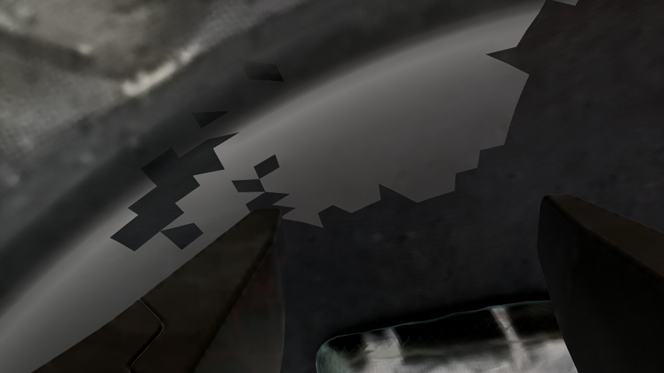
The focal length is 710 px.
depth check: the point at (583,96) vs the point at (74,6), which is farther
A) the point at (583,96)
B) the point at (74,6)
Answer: A)
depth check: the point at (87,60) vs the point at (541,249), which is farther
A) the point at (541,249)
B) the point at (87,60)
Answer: B)
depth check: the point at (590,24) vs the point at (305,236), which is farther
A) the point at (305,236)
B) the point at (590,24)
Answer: A)
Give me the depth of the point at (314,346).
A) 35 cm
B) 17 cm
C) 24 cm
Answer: C)
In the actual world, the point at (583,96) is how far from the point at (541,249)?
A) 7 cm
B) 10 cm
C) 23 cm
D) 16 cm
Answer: B)
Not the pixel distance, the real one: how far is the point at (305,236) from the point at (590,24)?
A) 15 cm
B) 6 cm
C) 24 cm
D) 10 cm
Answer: D)
